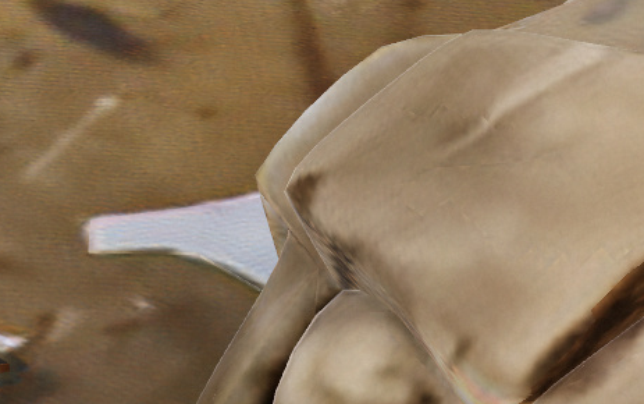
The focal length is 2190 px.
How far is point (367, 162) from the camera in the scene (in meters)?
0.436

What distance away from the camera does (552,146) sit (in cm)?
41.9

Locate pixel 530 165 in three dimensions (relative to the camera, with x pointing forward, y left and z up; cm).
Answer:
(41.8, -4.0, 0.7)

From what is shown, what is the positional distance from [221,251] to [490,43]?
0.154 m

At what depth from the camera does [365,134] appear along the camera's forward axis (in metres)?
0.448

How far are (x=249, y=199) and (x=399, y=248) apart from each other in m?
0.166

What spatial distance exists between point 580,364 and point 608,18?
0.090 m

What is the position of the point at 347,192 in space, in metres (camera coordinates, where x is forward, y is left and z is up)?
(0.434, -0.005, 0.002)

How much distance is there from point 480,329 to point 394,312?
3.5 cm

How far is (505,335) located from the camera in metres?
0.405

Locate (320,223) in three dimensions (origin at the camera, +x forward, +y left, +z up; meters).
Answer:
(0.440, 0.000, -0.004)

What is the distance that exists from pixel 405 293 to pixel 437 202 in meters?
0.019

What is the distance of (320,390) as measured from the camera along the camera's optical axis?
441 millimetres

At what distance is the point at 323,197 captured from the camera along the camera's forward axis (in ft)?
1.434

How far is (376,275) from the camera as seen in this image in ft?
1.418

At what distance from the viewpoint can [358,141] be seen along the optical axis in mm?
447

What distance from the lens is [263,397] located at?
0.482m

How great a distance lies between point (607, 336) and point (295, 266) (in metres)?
0.089
